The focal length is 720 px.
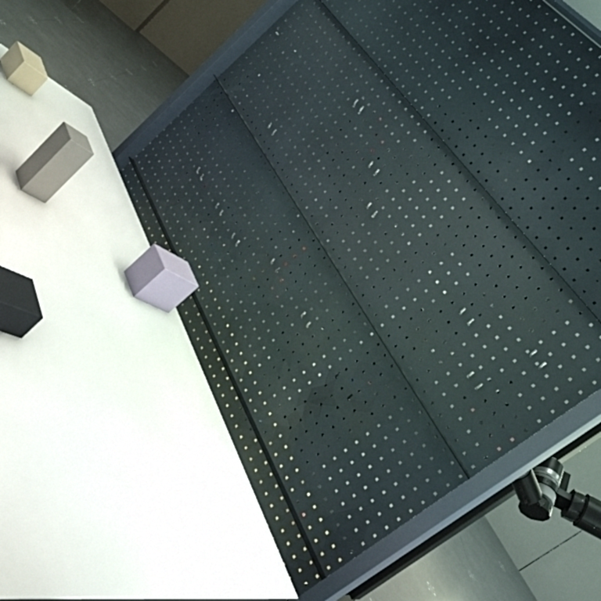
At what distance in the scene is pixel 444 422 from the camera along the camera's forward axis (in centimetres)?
118.1

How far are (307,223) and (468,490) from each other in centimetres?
61.7

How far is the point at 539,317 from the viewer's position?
3.781 feet

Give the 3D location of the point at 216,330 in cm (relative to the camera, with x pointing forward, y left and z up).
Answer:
(150.4, 17.5, -6.3)

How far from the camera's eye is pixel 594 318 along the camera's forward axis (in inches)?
43.60

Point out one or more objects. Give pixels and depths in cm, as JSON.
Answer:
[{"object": "beige box", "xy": [25, 66], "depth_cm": 143.4}, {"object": "tall grey box", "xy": [66, 145], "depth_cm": 115.5}, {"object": "pale lilac box", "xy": [158, 281], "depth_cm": 124.6}]

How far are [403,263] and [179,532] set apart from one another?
63.9 cm

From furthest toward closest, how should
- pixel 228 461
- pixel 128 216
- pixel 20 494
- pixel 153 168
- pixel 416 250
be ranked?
pixel 153 168
pixel 128 216
pixel 416 250
pixel 228 461
pixel 20 494

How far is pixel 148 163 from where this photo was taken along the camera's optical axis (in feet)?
5.891

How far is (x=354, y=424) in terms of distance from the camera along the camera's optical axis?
1.265 m

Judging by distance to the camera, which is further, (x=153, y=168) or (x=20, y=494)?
(x=153, y=168)

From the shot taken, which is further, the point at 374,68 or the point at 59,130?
the point at 374,68

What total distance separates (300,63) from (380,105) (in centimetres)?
26.7

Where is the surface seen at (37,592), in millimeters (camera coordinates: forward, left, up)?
(683, 249, -276)

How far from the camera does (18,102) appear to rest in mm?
1414

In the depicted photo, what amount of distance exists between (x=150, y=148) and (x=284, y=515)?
0.992 meters

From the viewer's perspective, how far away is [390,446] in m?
1.216

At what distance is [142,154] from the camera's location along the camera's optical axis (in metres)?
1.821
